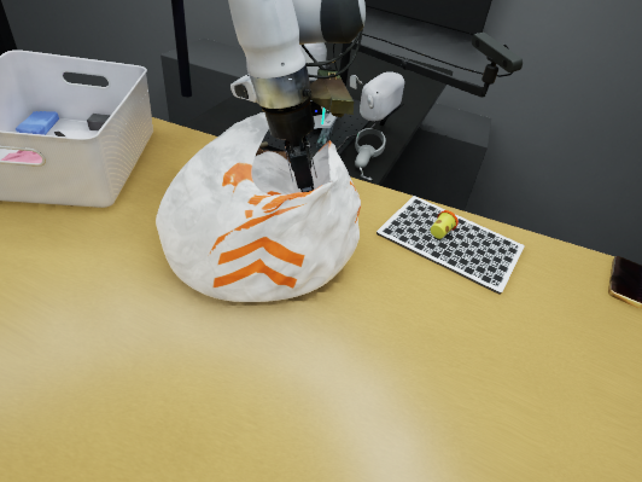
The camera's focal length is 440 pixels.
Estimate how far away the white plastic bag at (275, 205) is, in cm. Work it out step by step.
Actual span ≈ 34.1 cm
Edge pixels: (167, 260), (347, 170)
Span in the image = √((347 − 167)² + (260 − 170)²) = 201 px
Distance = focal length × actual span ÷ span in the image = 440 × 34.1 ÷ 201 = 74.6 cm
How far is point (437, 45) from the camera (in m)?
2.375
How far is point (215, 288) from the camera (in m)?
0.729
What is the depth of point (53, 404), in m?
0.581
